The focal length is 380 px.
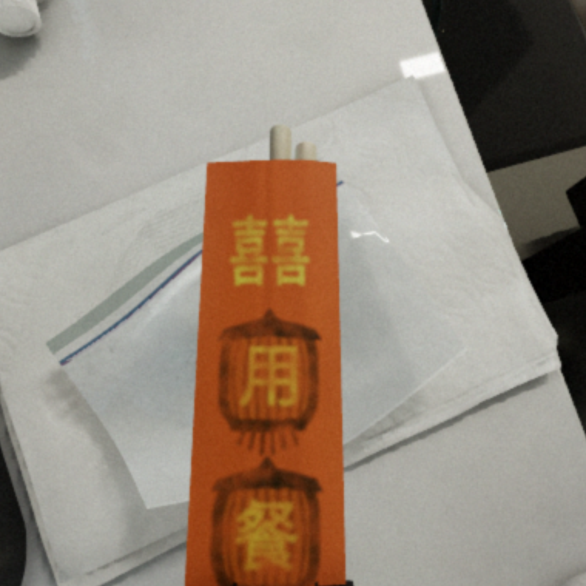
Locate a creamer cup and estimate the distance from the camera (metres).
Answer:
(8, 5), 0.233 metres

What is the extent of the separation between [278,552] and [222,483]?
1.5cm

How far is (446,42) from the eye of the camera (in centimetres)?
127.0

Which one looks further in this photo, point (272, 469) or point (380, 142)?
point (380, 142)

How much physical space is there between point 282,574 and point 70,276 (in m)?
0.21

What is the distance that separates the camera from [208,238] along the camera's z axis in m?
0.08

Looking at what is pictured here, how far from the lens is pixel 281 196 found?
0.263 ft

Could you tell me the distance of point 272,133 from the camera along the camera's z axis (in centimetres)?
8.5

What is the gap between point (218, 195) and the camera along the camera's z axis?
8.2cm

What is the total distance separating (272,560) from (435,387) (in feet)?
0.52

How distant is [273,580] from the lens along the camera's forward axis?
0.196 feet

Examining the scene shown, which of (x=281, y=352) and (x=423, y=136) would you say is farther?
(x=423, y=136)

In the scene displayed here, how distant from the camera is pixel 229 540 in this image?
0.203ft

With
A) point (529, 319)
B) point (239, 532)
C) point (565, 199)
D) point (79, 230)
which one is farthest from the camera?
point (565, 199)

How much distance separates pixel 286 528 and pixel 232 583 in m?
0.01

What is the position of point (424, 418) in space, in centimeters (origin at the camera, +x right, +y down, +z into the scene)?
(7.0, 6.6, 19.2)

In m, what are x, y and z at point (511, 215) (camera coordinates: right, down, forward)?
(0.657, -0.228, 1.149)

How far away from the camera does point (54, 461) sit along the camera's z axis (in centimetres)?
19.1
